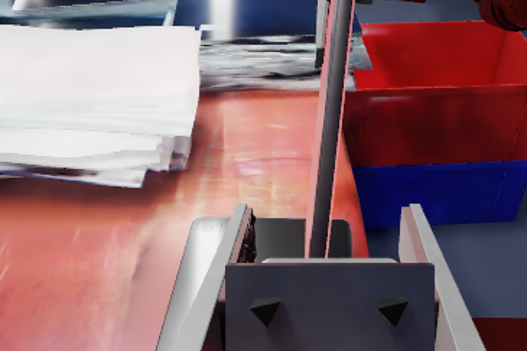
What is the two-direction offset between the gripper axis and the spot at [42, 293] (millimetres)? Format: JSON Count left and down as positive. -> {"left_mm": 283, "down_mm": 219}
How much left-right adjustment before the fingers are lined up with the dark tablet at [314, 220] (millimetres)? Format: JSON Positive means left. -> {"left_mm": 7}
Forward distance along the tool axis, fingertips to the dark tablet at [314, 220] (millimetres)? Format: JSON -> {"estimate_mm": 47}
